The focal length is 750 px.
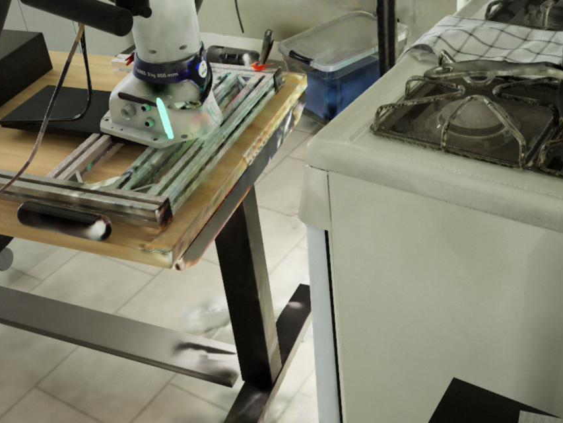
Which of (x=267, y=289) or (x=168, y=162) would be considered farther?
(x=267, y=289)

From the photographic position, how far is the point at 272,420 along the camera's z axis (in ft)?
5.754

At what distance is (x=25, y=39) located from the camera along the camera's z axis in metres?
1.622

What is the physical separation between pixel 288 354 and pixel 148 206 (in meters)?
0.698

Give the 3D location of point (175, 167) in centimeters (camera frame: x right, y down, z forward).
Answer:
(-17.7, -7.3, 123.9)

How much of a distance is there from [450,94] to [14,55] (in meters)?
1.006

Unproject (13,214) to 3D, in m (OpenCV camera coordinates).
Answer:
(-0.448, 0.005, 1.240)

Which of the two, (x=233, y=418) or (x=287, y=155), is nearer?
(x=233, y=418)

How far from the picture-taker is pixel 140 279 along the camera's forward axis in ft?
7.303

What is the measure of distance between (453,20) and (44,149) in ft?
2.552

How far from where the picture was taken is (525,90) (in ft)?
3.472

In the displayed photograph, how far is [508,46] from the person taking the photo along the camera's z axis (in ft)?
3.795

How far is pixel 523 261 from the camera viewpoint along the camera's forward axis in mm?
870

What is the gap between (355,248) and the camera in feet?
3.353

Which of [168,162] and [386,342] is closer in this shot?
[386,342]

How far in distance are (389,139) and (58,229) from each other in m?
0.531

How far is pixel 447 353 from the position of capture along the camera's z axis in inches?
40.55
